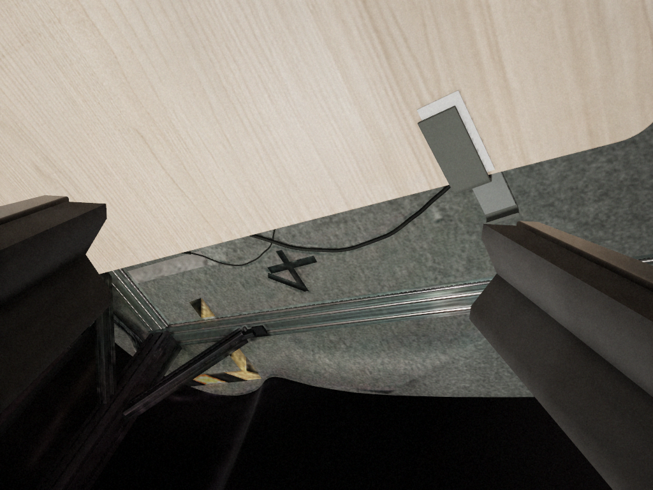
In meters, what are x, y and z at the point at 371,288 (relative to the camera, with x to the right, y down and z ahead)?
(0.109, 0.106, 1.170)

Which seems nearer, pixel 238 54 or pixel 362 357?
pixel 238 54

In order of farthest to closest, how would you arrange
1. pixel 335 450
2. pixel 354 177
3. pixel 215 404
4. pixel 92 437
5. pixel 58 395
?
pixel 215 404 → pixel 58 395 → pixel 335 450 → pixel 92 437 → pixel 354 177

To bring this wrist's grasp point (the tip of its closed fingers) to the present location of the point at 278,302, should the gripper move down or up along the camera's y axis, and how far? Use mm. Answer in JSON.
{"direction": "down", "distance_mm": 152}

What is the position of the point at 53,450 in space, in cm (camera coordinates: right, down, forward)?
(-77.8, 58.4, 137.5)

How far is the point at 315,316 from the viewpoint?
1255 millimetres

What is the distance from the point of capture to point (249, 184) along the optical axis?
0.286 metres

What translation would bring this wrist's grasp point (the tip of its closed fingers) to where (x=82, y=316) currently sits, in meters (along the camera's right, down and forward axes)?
(-0.037, 0.012, -0.025)

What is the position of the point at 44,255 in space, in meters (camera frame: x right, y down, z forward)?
(-0.043, 0.002, 0.073)

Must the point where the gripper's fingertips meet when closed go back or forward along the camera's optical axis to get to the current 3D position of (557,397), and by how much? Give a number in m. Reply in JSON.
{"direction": "back", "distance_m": 0.042}

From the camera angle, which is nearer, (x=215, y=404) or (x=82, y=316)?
(x=82, y=316)

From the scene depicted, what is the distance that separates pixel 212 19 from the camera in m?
0.232

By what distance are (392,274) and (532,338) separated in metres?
1.051

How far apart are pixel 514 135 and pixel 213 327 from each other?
1279 millimetres

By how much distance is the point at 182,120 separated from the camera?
27.1cm

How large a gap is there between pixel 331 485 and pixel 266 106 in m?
1.234

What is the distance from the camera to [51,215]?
0.082 m

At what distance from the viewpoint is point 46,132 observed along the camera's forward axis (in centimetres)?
30.4

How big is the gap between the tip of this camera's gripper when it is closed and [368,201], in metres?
0.164

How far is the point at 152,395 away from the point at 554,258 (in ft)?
4.530

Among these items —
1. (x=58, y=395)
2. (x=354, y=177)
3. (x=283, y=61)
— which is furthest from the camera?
(x=58, y=395)

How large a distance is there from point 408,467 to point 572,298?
4.278 feet

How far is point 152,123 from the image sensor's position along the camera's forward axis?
278 millimetres

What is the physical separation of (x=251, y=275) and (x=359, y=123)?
1.045 metres

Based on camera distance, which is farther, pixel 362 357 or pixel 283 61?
pixel 362 357

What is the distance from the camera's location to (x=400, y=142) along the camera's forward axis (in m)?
0.244

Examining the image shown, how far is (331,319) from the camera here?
124.6 centimetres
